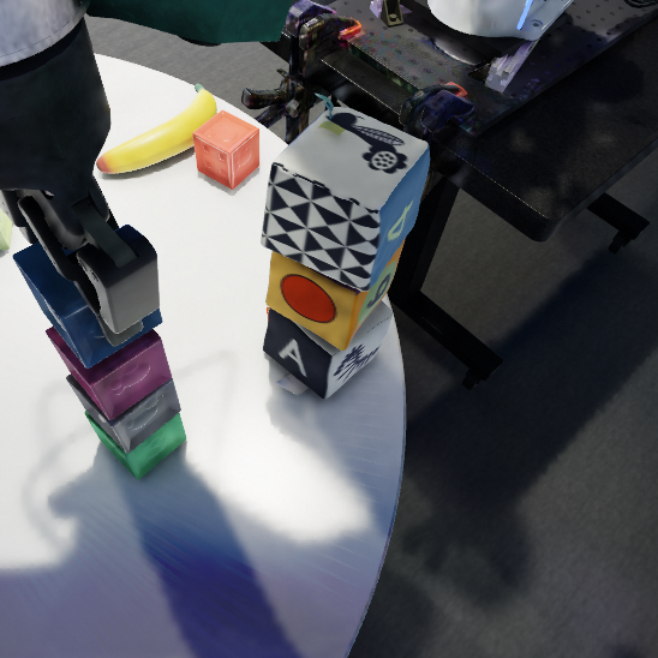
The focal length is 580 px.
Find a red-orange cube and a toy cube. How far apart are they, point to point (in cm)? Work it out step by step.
Red-orange cube: at (221, 142), depth ~ 64.3 cm
Toy cube: at (292, 346), depth ~ 51.1 cm
Offset across the image ~ 24.3 cm
Depth offset = 64.3 - 51.1 = 13.2 cm
Straight-line distance = sqrt(offset across the image**2 + depth offset**2) = sqrt(24.3**2 + 13.2**2) = 27.7 cm
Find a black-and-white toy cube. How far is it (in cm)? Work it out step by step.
Location: (370, 201)
Edge pixels: (310, 267), (376, 120)
Size in pixels = sqrt((376 - 310)**2 + (267 - 120)**2) = 161 px
True size ~ 10.6 cm
Depth = focal length * true size / size in pixels = 580 * 10.6 / 161 = 38.2 cm
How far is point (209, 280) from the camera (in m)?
0.606
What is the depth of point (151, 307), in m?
0.292
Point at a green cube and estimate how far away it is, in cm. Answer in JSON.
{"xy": [145, 454], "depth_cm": 48.0}
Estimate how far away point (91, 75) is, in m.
0.222
